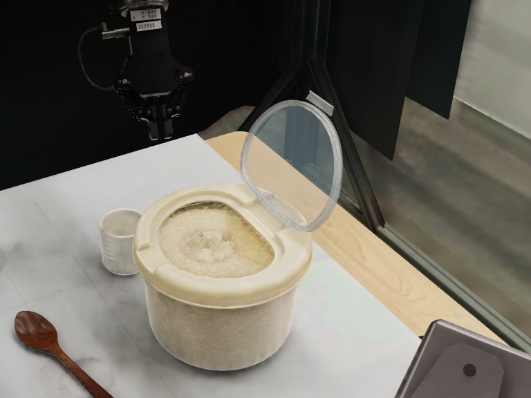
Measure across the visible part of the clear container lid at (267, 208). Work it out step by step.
True size ≈ 24.1 cm
Opposite edges: (164, 294), (341, 148)
Size in pixels = √((341 − 164)² + (294 − 148)²) = 229 px
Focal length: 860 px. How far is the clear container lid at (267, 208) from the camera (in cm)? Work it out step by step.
Depth = focal length × true size / size in pixels = 860 × 24.1 / 229 = 90.5 cm
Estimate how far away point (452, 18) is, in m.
2.429
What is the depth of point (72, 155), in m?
2.420
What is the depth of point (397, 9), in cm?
203.9
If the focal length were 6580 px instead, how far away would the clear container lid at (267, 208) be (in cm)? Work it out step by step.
Depth = focal length × true size / size in pixels = 6580 × 24.1 / 229 = 692.5 cm
